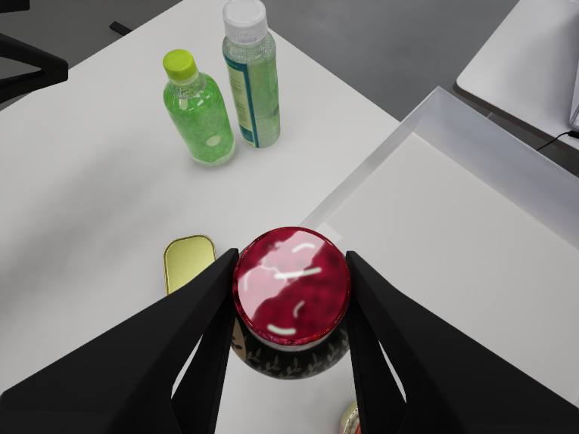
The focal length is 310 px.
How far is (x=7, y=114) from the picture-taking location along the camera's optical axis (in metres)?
0.46

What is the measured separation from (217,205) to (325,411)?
268 mm

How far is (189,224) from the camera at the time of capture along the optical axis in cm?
39.8

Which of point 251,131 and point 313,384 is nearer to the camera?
point 313,384

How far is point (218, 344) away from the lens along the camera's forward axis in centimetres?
9.7

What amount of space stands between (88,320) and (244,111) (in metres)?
0.30

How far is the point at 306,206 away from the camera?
1.336 ft

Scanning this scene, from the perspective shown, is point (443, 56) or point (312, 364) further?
point (443, 56)

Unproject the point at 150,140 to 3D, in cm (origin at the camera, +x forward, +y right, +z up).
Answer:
(44.5, -19.9, 11.0)

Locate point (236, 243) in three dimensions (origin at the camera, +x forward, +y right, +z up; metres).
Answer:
(0.388, -0.066, -0.034)

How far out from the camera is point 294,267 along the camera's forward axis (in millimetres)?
97

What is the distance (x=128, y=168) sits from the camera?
42.8 centimetres

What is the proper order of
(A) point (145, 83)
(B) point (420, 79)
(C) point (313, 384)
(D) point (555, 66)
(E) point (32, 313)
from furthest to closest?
(B) point (420, 79)
(D) point (555, 66)
(A) point (145, 83)
(E) point (32, 313)
(C) point (313, 384)

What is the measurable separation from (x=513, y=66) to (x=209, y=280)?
2.643 ft

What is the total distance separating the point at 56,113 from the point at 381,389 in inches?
22.30

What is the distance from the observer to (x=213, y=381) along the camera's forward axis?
9.1 centimetres

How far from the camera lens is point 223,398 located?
12.85 inches
